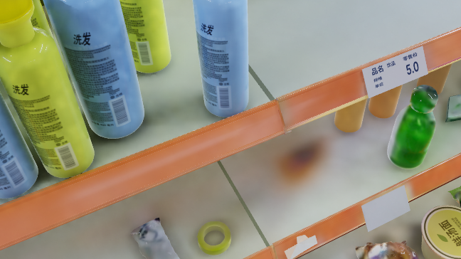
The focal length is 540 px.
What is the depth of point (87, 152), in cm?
51.9
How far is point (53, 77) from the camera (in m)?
0.437
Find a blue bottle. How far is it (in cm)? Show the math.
Position in the image: (85, 30)
Edges: (64, 61), (129, 40)
Size in the image = √((129 - 64)² + (61 - 40)²) = 68 px
Real size ≈ 6.0 cm
Depth = focal length · real size / size in the image = 540 · 6.0 / 68 = 47.6 cm
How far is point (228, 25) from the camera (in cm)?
48.5
